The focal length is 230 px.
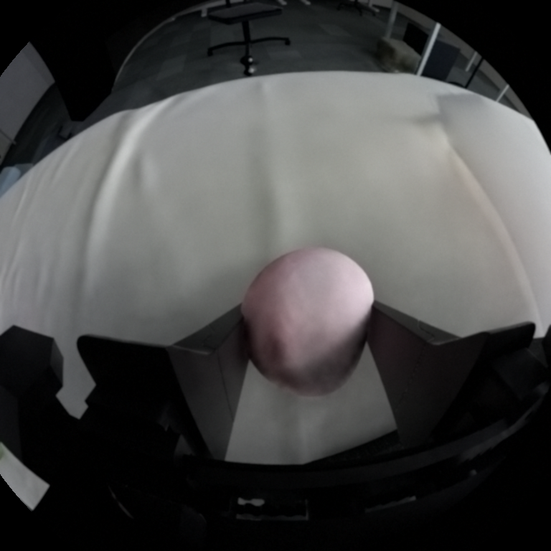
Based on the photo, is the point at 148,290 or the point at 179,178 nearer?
the point at 148,290

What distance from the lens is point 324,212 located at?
0.532ft

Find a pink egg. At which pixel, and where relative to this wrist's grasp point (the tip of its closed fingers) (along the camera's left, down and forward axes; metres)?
[320,338], offset (0.000, 0.005, -0.035)

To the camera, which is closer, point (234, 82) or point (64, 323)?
point (64, 323)

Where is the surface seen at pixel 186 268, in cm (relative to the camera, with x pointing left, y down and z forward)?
(6.3, -0.5, 15.7)

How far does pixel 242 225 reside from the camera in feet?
0.535

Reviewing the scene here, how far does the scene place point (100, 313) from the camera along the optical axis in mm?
153

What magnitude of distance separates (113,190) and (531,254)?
1.458ft

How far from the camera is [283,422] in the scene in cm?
13.0

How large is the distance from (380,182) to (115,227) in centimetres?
22.8

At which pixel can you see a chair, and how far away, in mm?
[227,18], 842 mm

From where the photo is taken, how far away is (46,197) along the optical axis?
7.56 inches

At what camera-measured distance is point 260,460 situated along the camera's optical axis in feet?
0.409

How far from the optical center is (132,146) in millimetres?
192

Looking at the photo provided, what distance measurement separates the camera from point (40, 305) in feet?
0.519

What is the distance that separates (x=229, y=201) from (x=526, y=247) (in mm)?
311

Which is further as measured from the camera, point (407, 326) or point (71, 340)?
point (71, 340)

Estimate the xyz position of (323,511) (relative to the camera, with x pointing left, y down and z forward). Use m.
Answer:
(-0.009, 0.044, 0.027)

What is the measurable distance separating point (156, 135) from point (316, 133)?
16.3 centimetres
